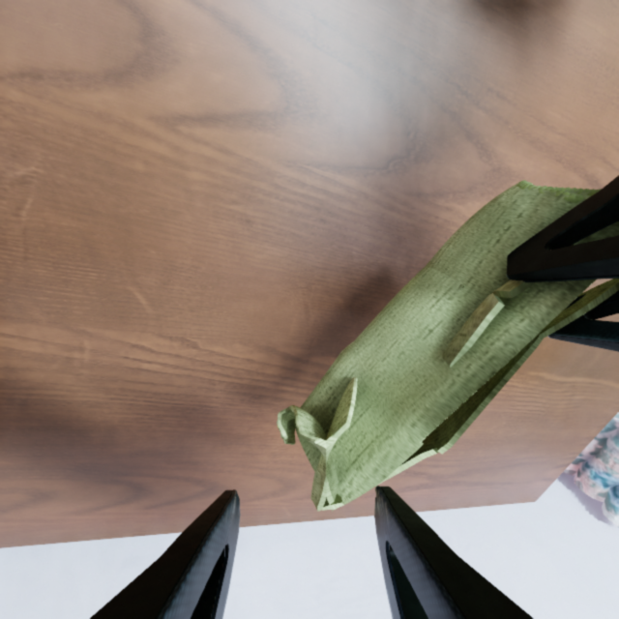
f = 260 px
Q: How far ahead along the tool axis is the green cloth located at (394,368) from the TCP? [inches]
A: Roughly 2.0 inches.
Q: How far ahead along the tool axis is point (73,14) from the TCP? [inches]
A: Roughly 4.2 inches.
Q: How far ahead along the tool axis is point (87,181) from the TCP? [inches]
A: Roughly 5.1 inches.
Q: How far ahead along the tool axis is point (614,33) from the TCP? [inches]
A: Roughly 6.8 inches.
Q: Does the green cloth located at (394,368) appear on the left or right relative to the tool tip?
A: Right!
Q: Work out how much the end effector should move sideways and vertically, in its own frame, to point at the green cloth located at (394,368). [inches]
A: The gripper should go 1.7 inches to the right and 1.4 inches up.
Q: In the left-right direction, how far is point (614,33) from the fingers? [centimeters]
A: My estimate is 25.5 centimeters to the right.
